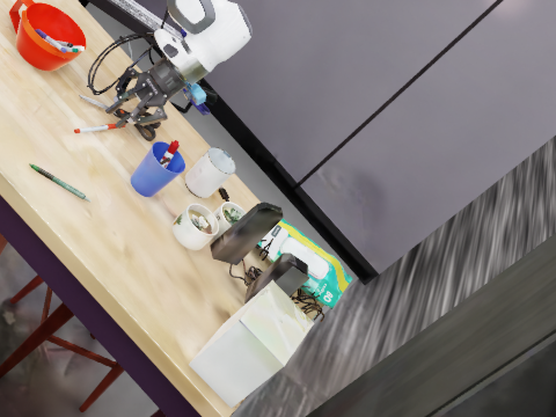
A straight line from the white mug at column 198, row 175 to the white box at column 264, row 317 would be 1.5 feet long.
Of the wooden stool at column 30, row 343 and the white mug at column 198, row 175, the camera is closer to the white mug.
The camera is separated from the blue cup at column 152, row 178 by 6.3 feet.
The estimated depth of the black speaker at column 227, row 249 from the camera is 6.5 feet.
